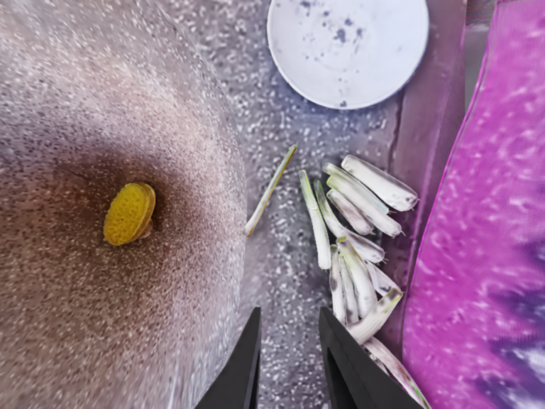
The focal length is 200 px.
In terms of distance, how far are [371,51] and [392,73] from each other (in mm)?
24

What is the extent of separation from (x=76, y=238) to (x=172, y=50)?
0.38 meters

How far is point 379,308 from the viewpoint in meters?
0.13

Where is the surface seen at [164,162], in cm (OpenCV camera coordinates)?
(-18.8, -7.2, 34.0)

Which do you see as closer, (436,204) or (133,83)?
(436,204)

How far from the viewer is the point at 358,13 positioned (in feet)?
0.47

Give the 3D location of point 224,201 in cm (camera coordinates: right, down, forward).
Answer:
(-6.1, -0.4, 24.8)

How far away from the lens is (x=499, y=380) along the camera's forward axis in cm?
12.0

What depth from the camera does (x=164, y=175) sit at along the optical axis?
359 mm

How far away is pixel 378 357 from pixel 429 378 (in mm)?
37

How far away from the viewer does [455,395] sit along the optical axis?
134 millimetres

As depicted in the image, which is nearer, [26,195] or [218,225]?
[218,225]

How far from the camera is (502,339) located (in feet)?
0.38

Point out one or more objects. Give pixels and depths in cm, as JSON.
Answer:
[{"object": "pinkish stalk", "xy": [353, 219], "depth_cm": 13.9}, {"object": "thick stalk", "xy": [392, 194], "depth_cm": 13.4}, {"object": "yellow scrub brush", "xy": [125, 213], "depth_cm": 34.6}]

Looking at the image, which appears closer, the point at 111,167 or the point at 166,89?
the point at 166,89

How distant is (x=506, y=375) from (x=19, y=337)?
20.63 inches

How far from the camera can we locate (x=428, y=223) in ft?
0.46

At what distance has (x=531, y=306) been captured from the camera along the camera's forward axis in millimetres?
105
